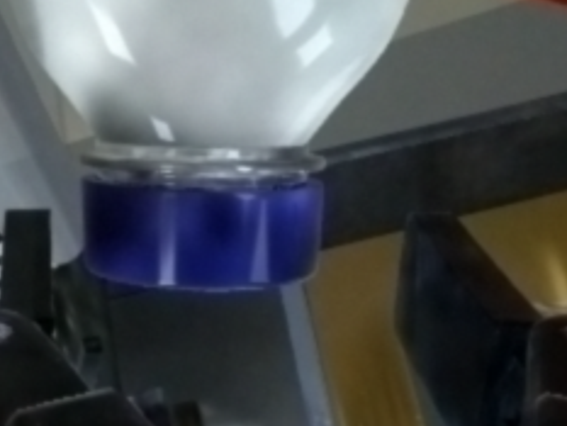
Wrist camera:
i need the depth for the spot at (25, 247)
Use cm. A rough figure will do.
About 15 cm.
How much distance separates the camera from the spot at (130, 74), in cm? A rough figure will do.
About 16 cm.
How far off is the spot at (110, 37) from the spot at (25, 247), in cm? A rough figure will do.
About 4 cm.
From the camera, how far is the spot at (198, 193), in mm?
About 164 mm.
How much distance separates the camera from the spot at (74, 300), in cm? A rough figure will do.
About 204 cm.
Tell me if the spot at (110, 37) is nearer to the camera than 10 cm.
No.
